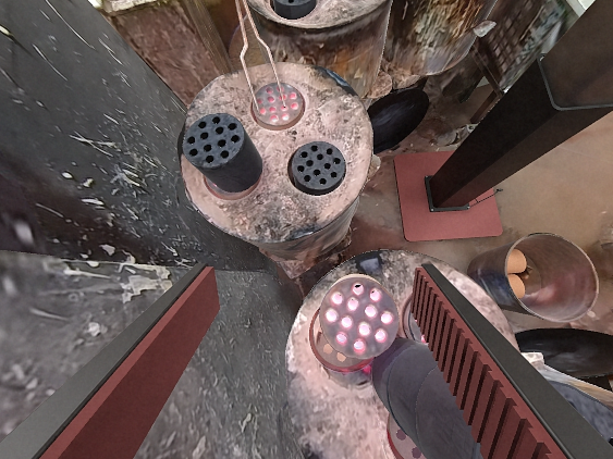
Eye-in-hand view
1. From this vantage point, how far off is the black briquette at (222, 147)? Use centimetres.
40.0
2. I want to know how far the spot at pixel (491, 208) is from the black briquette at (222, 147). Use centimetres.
132.8
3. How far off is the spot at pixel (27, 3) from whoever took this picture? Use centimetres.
40.6
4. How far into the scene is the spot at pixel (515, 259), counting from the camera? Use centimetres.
99.8
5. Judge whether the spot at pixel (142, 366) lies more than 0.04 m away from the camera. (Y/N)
Y.
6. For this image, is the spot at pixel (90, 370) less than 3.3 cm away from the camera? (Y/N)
N.
